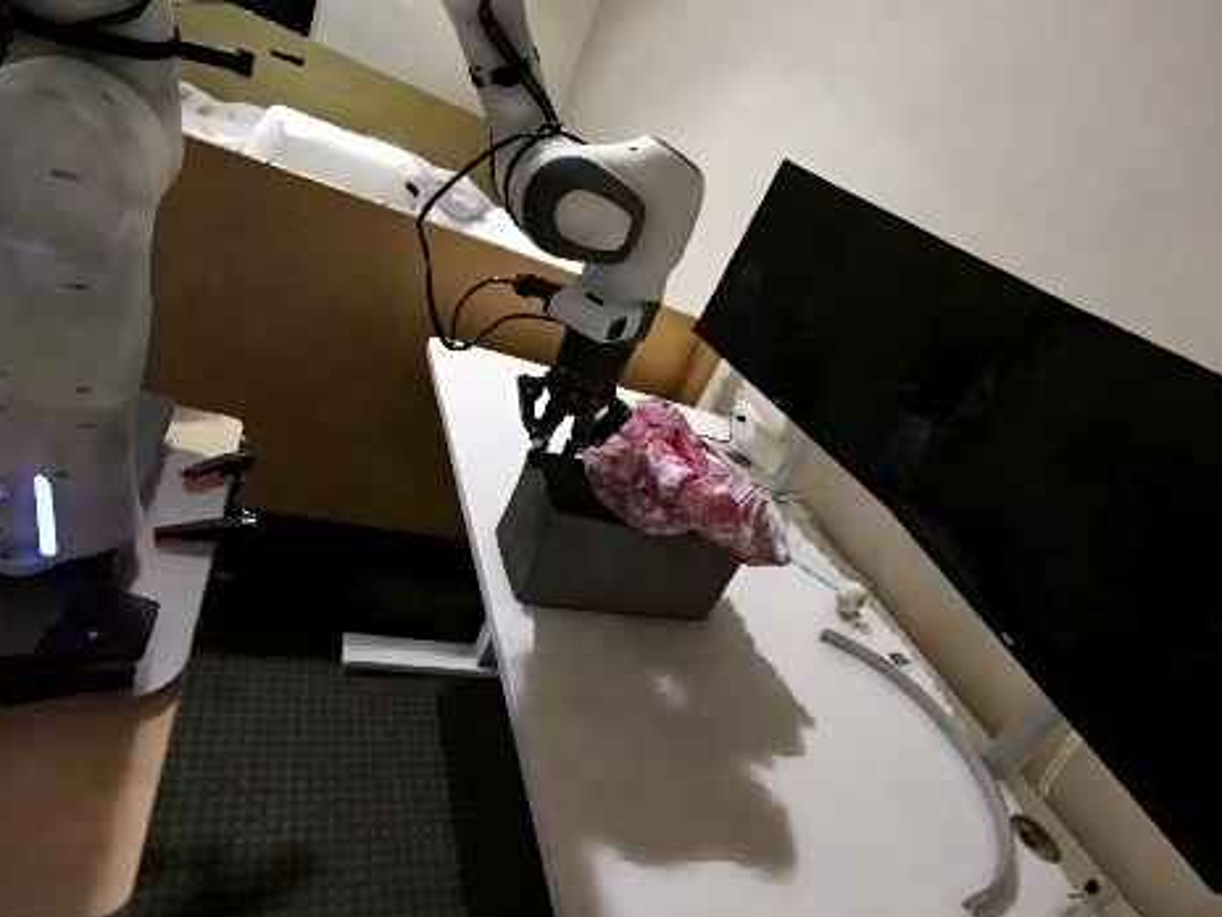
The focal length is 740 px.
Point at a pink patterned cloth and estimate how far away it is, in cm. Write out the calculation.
Position in the image: (657, 496)
Endpoints: (655, 534), (728, 463)
Apparent size = sqrt((728 - 655)^2 + (534 - 463)^2) = 102 px
Actual size ≈ 12.5 cm
Depth = focal length * actual size / apparent size = 740 * 12.5 / 102 = 90.7 cm
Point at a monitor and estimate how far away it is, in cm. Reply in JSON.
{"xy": [1204, 575], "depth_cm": 70.5}
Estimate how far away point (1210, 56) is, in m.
0.99
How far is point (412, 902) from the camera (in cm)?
133.5
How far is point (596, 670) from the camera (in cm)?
83.2
